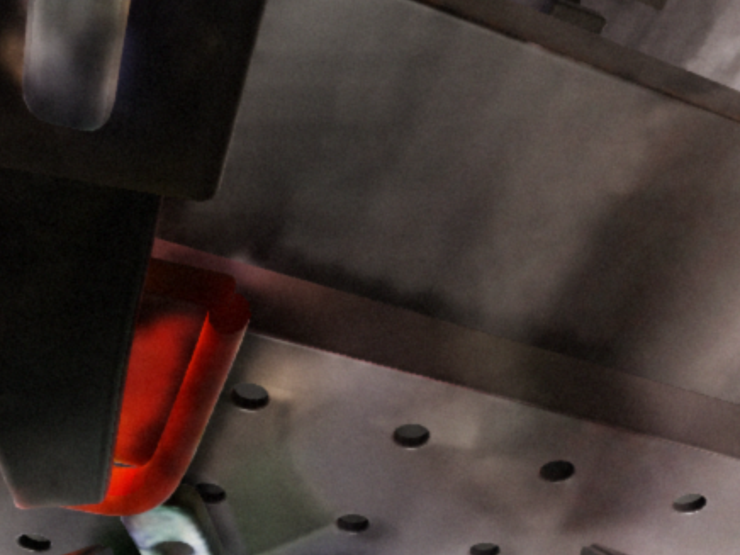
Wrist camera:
**What's the distance to point (454,134) from the camera position?**
3.6 in

**Which object lies further away from the lens, point (297,163) or point (406,523)?**
Point (406,523)

**Give me the depth of point (392,158).**
3.7 in

